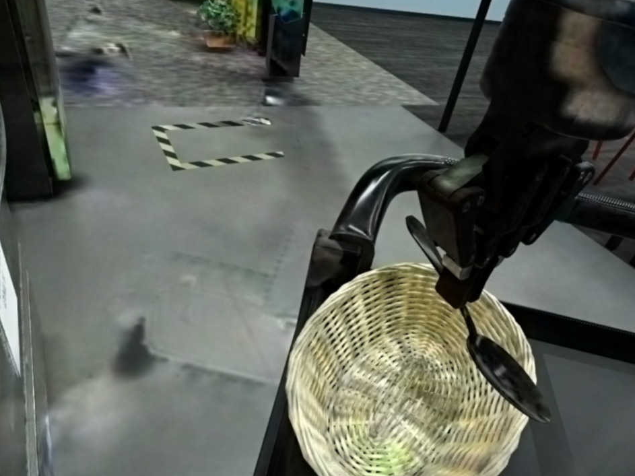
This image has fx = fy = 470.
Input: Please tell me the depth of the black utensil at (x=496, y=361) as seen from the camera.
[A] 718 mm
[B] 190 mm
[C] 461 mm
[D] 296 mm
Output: [D]
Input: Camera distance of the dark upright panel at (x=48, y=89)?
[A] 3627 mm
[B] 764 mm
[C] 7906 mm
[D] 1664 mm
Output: [D]
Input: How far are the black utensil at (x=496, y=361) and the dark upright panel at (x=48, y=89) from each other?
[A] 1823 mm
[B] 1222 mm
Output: [A]
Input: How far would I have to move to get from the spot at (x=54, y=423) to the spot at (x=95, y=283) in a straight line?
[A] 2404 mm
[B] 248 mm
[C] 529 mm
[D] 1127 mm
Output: [C]
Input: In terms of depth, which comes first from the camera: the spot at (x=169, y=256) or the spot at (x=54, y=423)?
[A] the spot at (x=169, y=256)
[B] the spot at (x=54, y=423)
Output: [B]
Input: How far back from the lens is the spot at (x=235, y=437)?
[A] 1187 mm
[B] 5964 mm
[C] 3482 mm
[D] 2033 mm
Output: [A]
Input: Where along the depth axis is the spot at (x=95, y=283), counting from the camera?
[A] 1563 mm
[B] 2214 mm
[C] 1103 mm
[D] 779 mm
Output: [A]
